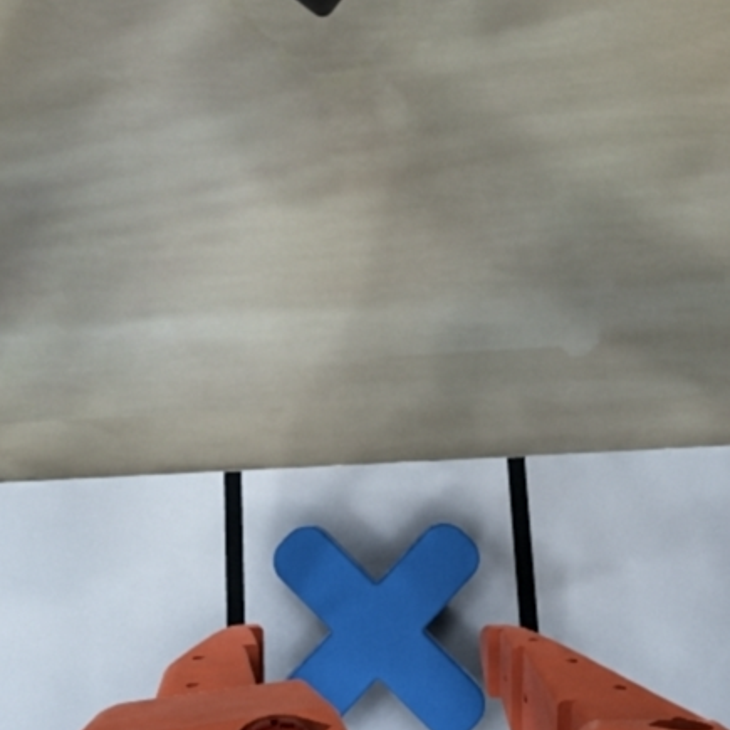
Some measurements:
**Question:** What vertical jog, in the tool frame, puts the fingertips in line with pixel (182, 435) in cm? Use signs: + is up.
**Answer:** 3.5

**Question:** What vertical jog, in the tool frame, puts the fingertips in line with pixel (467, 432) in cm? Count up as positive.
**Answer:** 3.6

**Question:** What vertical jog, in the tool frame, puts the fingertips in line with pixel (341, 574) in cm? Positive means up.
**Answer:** 1.0

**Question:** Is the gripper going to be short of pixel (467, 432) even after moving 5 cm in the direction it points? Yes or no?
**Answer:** No.

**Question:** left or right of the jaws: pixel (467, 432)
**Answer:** right

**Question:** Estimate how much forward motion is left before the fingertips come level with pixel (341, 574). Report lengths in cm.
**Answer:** 0.7

